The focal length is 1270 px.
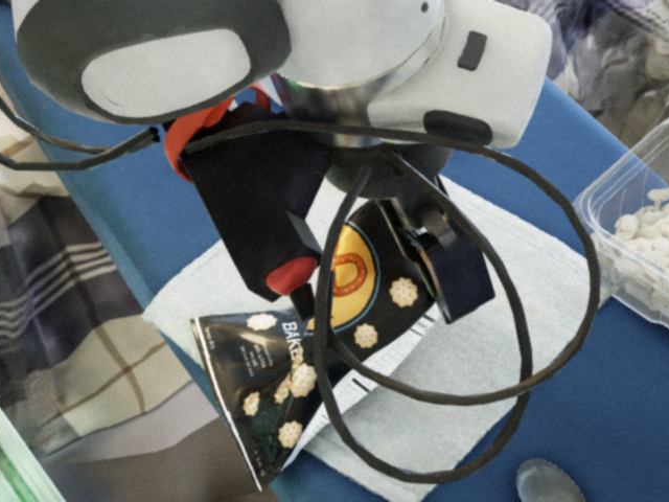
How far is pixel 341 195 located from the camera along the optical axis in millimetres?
903

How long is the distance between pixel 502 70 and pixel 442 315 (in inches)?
7.61

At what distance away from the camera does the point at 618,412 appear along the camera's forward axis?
2.555 feet

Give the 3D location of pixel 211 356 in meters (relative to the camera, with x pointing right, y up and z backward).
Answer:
(-0.077, -0.066, -0.802)

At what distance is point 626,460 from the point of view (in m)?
0.757

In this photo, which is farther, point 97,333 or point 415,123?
point 97,333

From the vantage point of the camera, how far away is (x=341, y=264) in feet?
2.452

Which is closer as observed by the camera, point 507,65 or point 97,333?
point 507,65

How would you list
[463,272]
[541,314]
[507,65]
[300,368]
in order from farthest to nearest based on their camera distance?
[541,314], [300,368], [463,272], [507,65]

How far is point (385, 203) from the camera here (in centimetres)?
67.3

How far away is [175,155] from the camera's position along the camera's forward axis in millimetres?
622

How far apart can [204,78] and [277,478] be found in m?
0.333

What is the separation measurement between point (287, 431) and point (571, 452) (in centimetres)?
17.0

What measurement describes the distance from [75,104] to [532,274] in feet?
1.335

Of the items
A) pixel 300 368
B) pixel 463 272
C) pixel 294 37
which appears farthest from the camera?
pixel 300 368

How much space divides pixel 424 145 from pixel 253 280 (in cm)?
11.1

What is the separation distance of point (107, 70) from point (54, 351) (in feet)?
2.734

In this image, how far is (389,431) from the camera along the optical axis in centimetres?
77.4

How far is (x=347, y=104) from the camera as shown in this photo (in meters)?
0.568

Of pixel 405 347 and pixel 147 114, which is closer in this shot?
pixel 147 114

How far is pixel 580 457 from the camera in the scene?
76.0cm

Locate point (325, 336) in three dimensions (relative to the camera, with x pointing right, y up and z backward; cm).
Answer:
(-0.4, -3.7, -56.0)

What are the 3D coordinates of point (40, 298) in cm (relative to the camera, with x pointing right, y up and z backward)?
(-29.7, -4.8, -128.4)
